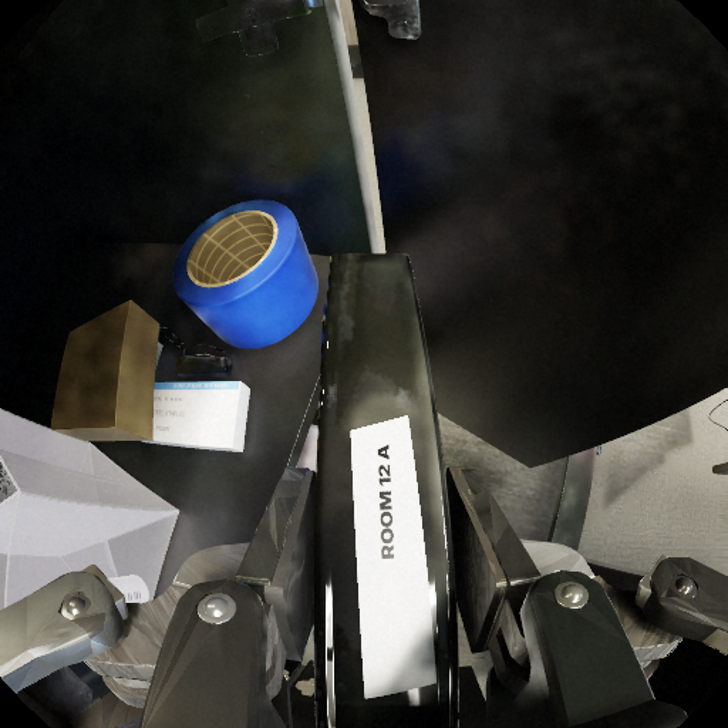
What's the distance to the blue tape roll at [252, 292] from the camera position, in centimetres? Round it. 22 cm
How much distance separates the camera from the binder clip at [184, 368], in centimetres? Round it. 27 cm
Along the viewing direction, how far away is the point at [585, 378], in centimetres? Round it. 25 cm
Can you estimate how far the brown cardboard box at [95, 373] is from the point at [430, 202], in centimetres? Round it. 30 cm
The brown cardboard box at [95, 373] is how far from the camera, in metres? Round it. 0.22 m
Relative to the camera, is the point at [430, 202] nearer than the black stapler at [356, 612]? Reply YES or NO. NO
